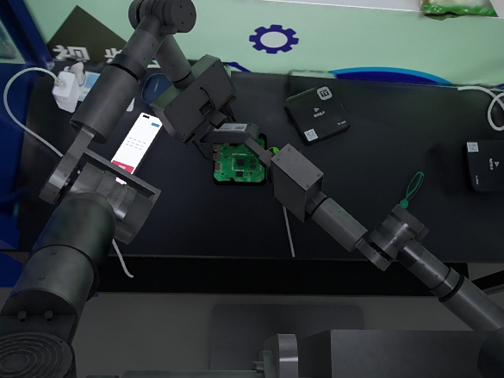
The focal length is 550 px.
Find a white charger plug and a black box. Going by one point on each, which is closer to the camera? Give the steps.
White charger plug: at (69, 87), depth ≈ 102.5 cm
Black box: at (494, 164), depth ≈ 114.8 cm
Depths: 102.5 < 114.8
Closer: white charger plug
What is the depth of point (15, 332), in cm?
49.1
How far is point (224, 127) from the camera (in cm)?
105.7
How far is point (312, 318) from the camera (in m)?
1.742
